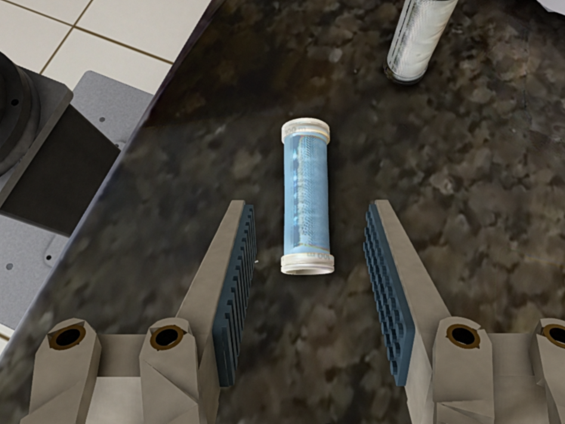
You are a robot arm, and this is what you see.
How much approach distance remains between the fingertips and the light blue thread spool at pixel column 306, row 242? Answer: 0.8 cm
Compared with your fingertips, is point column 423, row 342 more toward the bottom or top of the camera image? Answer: bottom
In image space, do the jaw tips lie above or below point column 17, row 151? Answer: below
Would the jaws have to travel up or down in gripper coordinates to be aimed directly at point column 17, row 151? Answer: down
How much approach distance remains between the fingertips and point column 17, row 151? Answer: 20.3 cm
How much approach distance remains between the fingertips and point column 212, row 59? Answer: 8.8 cm
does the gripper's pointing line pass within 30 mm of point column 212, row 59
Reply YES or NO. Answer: NO
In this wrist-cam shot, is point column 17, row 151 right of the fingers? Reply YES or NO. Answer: NO
